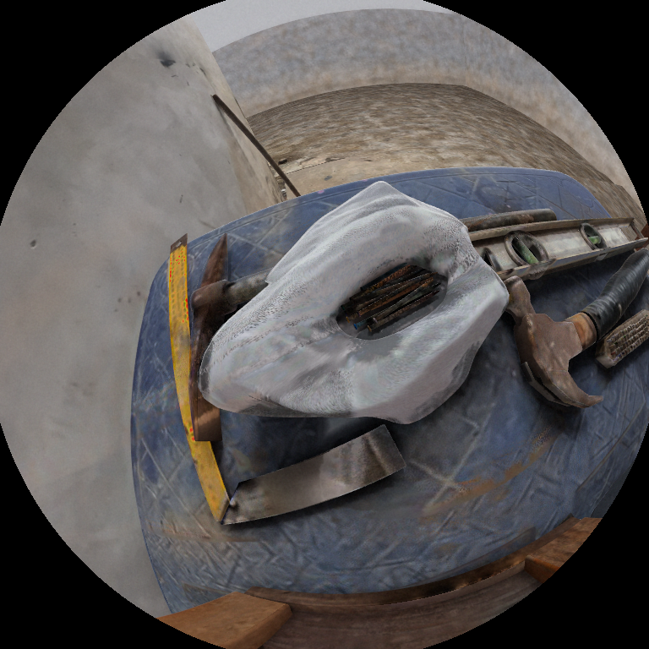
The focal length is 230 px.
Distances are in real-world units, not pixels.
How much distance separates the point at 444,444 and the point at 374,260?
13.1 centimetres

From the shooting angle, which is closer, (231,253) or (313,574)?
(313,574)

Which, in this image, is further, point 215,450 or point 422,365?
point 215,450

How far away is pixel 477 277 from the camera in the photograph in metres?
0.120

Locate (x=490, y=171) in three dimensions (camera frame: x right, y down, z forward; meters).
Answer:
(0.230, -0.212, 0.217)

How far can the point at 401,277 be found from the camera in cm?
15.0

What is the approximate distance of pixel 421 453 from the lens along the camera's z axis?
0.426ft

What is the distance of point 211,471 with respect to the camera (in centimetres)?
14.9

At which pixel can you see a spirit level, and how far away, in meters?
[553,242], 0.143 meters

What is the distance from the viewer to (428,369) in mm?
104

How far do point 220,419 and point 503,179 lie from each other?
431mm

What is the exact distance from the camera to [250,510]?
0.125 metres

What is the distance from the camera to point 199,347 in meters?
0.172

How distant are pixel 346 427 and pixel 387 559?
111 millimetres

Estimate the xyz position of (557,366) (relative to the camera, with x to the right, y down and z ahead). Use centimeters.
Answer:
(15.8, 2.8, 10.0)

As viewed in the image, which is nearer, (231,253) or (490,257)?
(490,257)

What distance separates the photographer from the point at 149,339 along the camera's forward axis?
0.239 meters

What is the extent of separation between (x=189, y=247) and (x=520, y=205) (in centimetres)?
44.9
